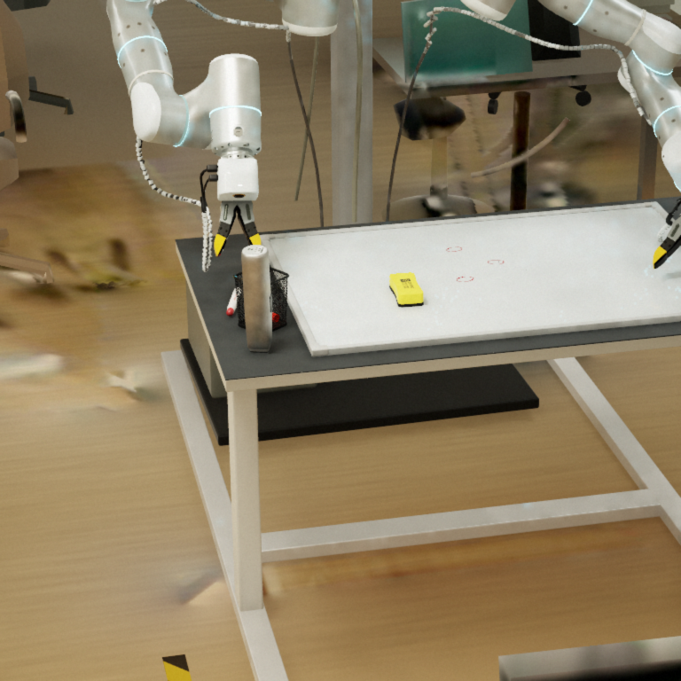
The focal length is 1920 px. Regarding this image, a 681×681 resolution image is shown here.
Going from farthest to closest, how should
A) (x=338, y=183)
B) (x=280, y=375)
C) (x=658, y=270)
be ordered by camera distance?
(x=338, y=183) → (x=658, y=270) → (x=280, y=375)

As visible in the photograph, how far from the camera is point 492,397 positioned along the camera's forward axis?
4941 mm

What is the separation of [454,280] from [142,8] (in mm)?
870

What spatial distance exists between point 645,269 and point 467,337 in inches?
19.87

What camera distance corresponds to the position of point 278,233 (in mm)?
4150

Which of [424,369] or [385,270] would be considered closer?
[424,369]

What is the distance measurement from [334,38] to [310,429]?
97.3 cm

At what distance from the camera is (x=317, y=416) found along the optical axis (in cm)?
485.4

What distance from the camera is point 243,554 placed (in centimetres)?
402.5

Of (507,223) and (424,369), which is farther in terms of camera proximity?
(507,223)

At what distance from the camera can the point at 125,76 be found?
12.745ft

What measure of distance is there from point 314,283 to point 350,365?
37.5 centimetres

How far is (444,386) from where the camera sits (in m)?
5.004

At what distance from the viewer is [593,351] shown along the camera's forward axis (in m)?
3.637

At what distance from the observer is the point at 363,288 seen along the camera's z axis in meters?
3.848

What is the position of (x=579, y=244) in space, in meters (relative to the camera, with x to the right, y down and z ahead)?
(0.505, -0.203, 4.054)

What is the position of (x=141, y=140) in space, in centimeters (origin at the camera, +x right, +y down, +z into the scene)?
(-40.9, -41.1, 394.2)
